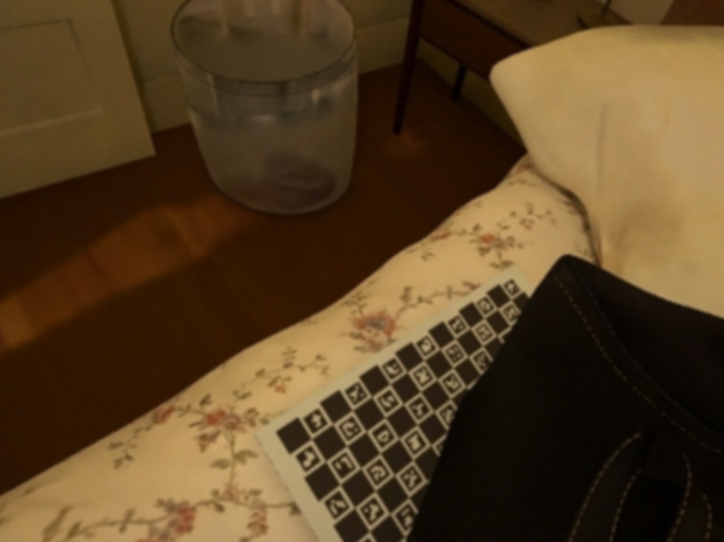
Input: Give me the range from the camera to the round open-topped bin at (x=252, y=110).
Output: 119.9 centimetres
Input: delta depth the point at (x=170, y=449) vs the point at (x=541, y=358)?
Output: 15.2 centimetres
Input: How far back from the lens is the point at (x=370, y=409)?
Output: 42.5 centimetres
